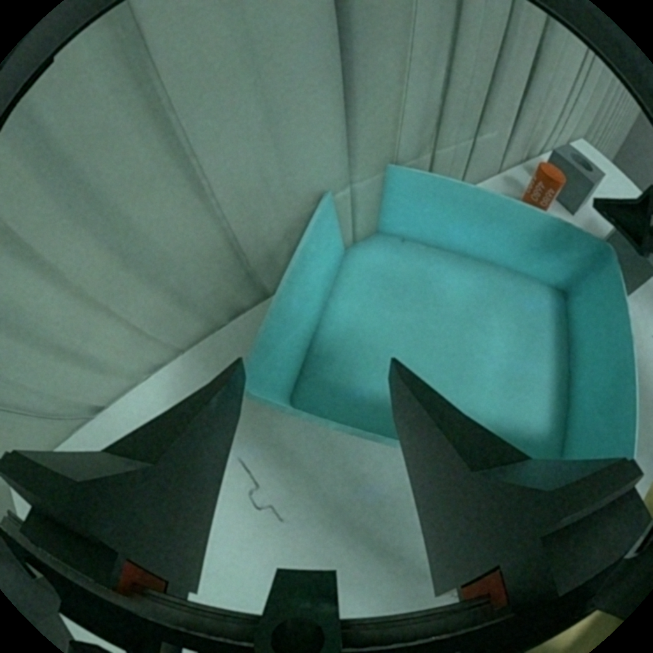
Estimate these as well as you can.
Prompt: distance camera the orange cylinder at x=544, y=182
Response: Estimated at 11.2 inches.

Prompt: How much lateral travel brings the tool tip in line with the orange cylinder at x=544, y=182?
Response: About 12.1 inches to the right, I think.

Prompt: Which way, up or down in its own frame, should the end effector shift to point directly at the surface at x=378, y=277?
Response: Move the gripper down.

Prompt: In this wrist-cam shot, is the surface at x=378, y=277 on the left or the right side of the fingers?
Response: Easy: right.

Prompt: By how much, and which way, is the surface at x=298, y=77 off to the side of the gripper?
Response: It comes to 0.6 inches to the left.

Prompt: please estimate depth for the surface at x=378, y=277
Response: I'd say 12.2 inches.

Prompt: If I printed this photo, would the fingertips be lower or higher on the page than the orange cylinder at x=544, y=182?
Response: The fingertips are lower in the photo.

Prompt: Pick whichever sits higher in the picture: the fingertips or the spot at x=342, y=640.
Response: In the picture, the fingertips appear higher than the spot at x=342, y=640.

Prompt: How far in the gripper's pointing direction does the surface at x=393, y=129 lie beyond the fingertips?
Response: 7.5 inches more.

